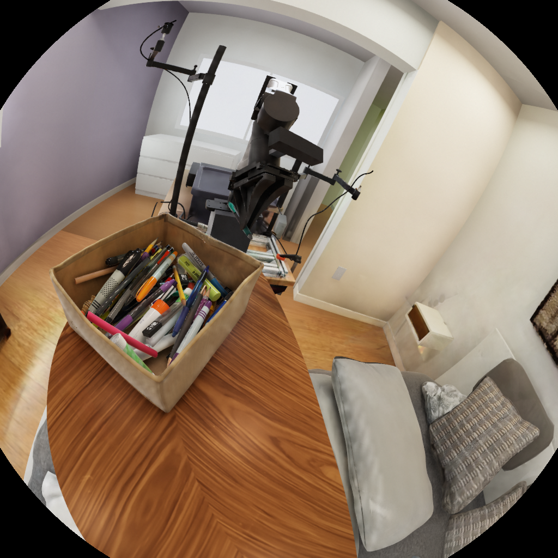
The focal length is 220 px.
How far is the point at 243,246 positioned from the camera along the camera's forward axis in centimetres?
76.7

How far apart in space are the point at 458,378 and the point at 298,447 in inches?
60.75

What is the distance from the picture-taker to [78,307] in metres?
0.232

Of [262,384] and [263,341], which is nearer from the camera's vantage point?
[262,384]

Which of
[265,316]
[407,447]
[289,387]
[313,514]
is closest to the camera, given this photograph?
[313,514]

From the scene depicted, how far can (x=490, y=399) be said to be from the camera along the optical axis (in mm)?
608

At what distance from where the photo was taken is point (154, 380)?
151mm

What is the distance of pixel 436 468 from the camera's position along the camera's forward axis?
1.985 ft

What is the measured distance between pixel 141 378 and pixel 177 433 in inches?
3.90

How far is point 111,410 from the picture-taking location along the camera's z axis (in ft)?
0.596

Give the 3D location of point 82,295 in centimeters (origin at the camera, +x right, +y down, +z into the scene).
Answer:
(-28.1, 2.4, 23.3)

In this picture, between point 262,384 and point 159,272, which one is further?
point 159,272

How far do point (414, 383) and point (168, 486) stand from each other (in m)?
1.294

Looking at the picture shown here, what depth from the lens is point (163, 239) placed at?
373 millimetres

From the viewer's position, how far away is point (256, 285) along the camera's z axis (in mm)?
463

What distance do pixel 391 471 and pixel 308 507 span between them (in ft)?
1.482

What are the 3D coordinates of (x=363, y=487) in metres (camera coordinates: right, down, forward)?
(0.229, 0.566, 0.392)
